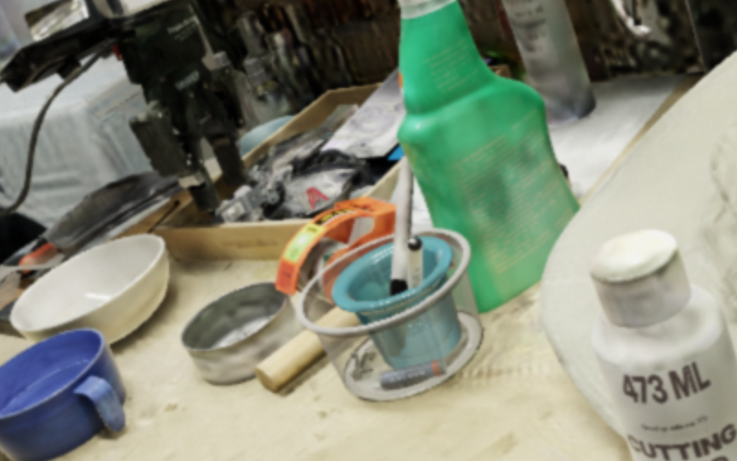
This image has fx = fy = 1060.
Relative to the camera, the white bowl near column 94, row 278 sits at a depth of 38.9in.
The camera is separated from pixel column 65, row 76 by 35.7in.
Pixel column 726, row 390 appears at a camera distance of 14.9in.
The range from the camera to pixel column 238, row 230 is 36.5in.
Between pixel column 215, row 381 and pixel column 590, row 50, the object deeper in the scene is pixel column 590, row 50.
